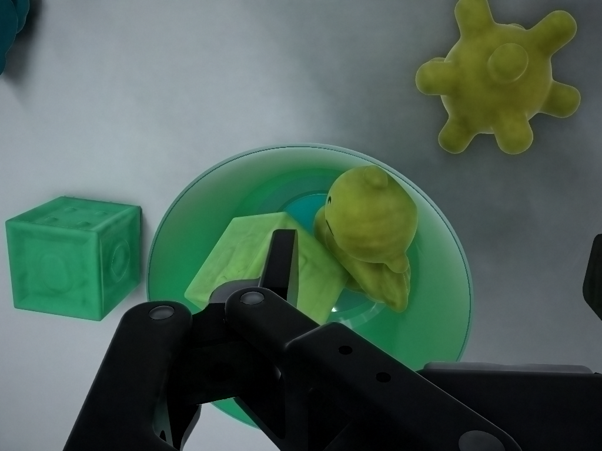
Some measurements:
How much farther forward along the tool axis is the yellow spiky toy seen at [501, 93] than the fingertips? The approach depth from the fingertips to the yellow spiky toy seen at [501, 93] is about 8.2cm.
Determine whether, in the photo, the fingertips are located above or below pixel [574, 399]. In the photo, the fingertips are above pixel [574, 399].
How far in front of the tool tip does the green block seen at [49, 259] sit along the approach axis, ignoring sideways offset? In the gripper's forward direction, the gap from the tips to the green block seen at [49, 259] measures 9.6cm.
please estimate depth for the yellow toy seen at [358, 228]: The yellow toy seen at [358, 228] appears at a camera distance of 23.2cm.
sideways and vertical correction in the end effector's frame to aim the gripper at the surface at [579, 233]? In the gripper's own frame, pointing the fingers straight at the surface at [579, 233] calls for a shift of 10.8cm to the right and 5.3cm down.
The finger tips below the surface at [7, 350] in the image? No.
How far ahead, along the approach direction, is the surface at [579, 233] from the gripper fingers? The along-axis distance from the fingertips to the surface at [579, 233] works out to 12.2cm.
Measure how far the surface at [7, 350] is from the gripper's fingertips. The gap between the jaw tips and the surface at [7, 350] is about 34.5cm.
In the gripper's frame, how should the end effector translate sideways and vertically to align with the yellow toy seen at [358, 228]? In gripper coordinates, pointing the fingers straight at the yellow toy seen at [358, 228] calls for a shift of 2.0cm to the left and 2.3cm down.
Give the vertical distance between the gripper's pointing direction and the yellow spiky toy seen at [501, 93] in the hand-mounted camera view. The TCP, moving up or down in the tool frame to center on the yellow spiky toy seen at [501, 93], needs to go 3.1cm up.
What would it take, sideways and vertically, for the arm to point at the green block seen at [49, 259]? In the plane perpendicular to the gripper's axis, the tool must move to align with the green block seen at [49, 259] by 18.6cm to the left and 6.4cm down.
